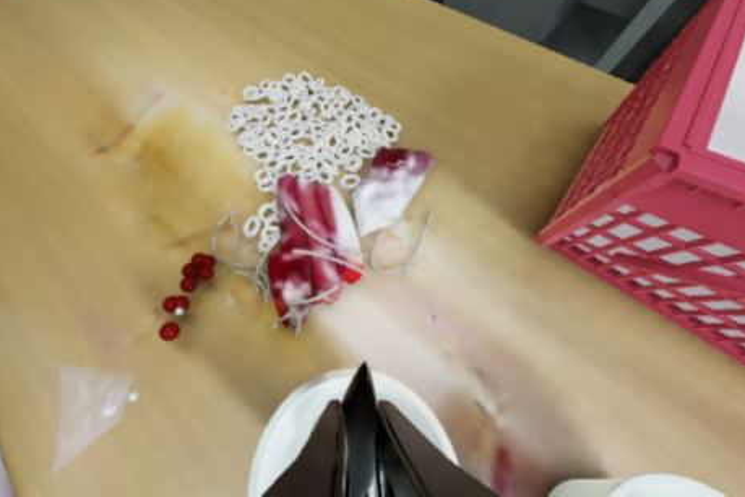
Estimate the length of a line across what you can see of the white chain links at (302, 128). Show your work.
True size ≈ 12.9 cm
Edge pixels: (244, 154), (363, 102)
Apparent size = √((363 - 244)² + (154 - 102)²) = 130 px
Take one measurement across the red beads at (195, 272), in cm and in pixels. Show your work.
True size ≈ 2.1 cm
Edge pixels: (181, 271), (214, 275)
Apparent size = √((214 - 181)² + (275 - 271)²) = 33 px
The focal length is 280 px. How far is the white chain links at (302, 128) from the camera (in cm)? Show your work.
Depth = focal length × true size / apparent size = 280 × 12.9 / 130 = 27.8 cm
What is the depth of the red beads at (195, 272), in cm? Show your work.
Depth = focal length × true size / apparent size = 280 × 2.1 / 33 = 17.8 cm
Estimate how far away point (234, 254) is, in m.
0.215
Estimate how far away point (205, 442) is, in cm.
16.1
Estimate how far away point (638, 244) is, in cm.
16.9
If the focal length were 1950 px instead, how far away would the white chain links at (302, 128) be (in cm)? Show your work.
Depth = focal length × true size / apparent size = 1950 × 12.9 / 130 = 193.5 cm
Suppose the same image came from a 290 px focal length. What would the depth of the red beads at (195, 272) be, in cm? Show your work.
Depth = focal length × true size / apparent size = 290 × 2.1 / 33 = 18.5 cm
